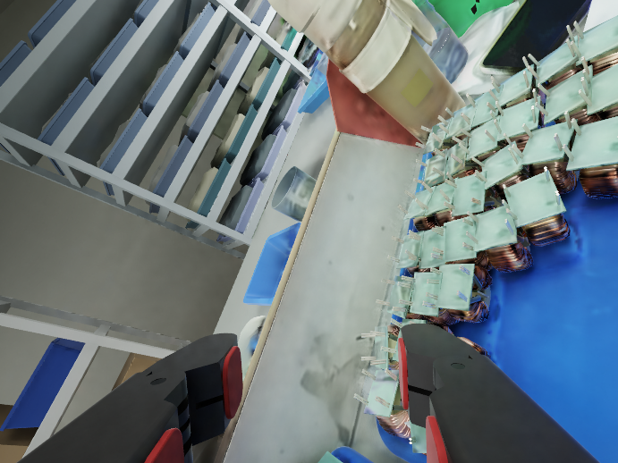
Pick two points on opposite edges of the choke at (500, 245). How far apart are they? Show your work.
Real size ≈ 4.7 cm
Opposite edges: (487, 211), (510, 271)
Size in pixels = √((510 − 487)² + (271 − 211)²) = 64 px
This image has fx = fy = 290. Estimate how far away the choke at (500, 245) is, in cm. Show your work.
Depth = focal length × real size ÷ size in pixels = 290 × 4.7 ÷ 64 = 21.3 cm
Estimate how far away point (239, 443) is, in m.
0.227
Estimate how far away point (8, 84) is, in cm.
121.3
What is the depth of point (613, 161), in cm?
16.3
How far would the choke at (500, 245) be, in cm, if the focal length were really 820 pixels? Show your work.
Depth = focal length × real size ÷ size in pixels = 820 × 4.7 ÷ 64 = 60.2 cm
